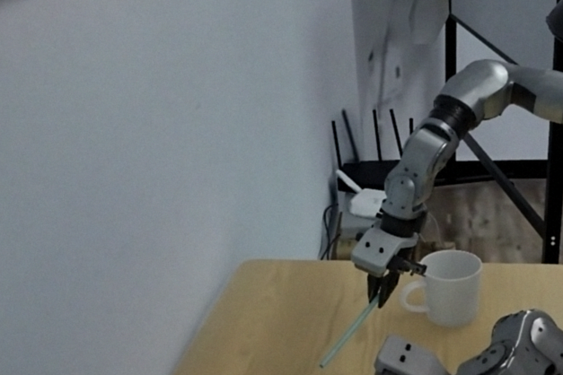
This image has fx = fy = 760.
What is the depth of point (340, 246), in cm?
233.4
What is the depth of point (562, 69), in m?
1.942
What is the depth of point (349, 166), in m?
2.659
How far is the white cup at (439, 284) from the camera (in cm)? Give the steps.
True span ~ 11.9 cm
Opposite edges: (436, 323), (443, 250)
Apparent span = sqrt((443 - 436)**2 + (323 - 250)**2) = 73 px
Distance from the camera = focal length * true span / apparent span = 760 * 11.9 / 73 = 123.9 cm
